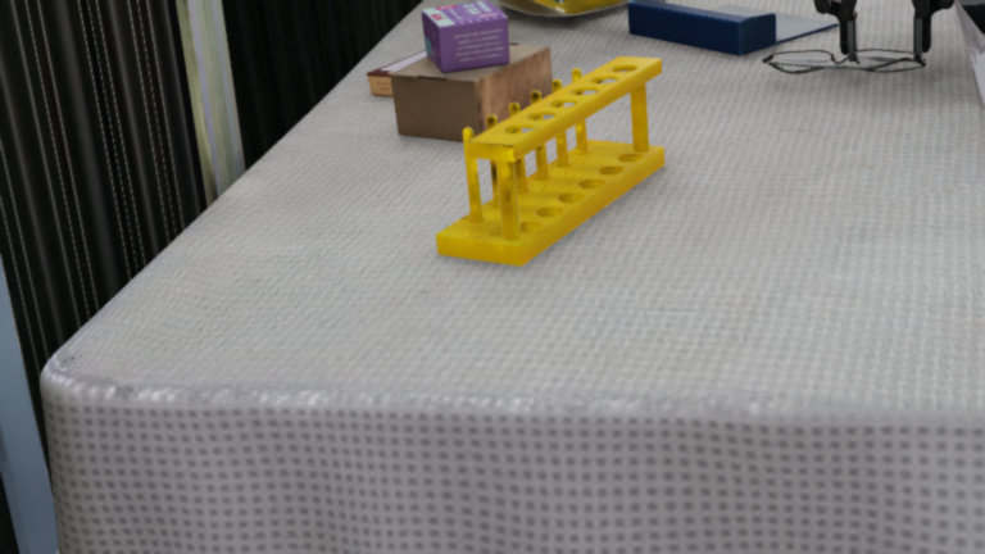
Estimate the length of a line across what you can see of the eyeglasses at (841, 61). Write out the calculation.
Actual span ≈ 13.4 cm
Edge pixels: (763, 62), (925, 60)
Span in the image = sqrt((925 - 763)^2 + (62 - 60)^2) = 162 px
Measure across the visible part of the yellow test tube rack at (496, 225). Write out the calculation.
Actual span ≈ 9.0 cm
Edge pixels: (523, 109), (584, 221)
Span in the image = sqrt((584 - 523)^2 + (221 - 109)^2) = 128 px
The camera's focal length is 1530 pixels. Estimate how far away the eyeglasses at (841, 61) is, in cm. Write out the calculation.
Depth = focal length * actual span / span in the image = 1530 * 13.4 / 162 = 126.6 cm
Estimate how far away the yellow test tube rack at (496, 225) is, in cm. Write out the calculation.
Depth = focal length * actual span / span in the image = 1530 * 9.0 / 128 = 107.6 cm
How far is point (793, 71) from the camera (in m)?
1.31
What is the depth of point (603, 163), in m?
1.13
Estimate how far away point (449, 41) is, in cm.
124.7
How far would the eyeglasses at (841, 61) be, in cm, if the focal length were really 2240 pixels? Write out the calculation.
Depth = focal length * actual span / span in the image = 2240 * 13.4 / 162 = 185.3 cm
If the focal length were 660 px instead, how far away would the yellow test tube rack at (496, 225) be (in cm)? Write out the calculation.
Depth = focal length * actual span / span in the image = 660 * 9.0 / 128 = 46.4 cm
